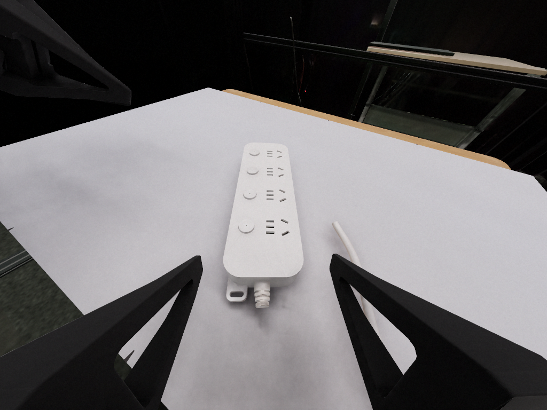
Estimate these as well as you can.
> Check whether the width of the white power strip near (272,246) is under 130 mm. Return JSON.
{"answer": true}
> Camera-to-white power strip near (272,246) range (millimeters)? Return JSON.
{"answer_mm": 139}
